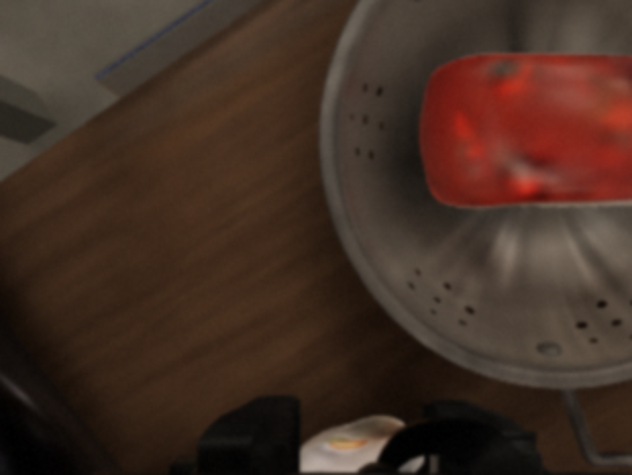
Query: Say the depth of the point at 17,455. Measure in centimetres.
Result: Depth: 17.0 cm.
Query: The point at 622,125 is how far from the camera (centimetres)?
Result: Depth: 16.2 cm.
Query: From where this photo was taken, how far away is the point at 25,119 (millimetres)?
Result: About 865 mm from the camera.
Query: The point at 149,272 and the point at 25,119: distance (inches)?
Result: My estimate is 27.9 in.
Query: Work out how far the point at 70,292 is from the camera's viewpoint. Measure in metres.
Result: Approximately 0.210 m.
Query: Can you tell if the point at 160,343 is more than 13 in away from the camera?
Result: No
